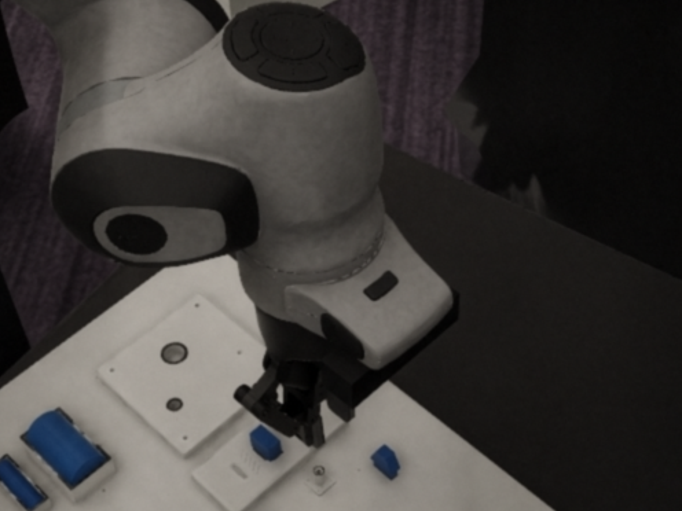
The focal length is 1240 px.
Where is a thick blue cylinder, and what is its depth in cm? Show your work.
Location: (51, 427)
Endpoints: (35, 419), (89, 473)
Size in pixels = sqrt((89 - 35)**2 + (473 - 419)**2) = 76 px
Real size ~ 5.9 cm
Distance from the camera = focal length * real size / size in pixels = 1240 * 5.9 / 76 = 96.3 cm
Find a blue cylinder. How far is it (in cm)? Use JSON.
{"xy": [17, 486], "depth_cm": 92.2}
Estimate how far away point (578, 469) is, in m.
0.912
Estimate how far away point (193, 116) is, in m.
0.617
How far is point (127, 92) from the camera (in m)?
0.641
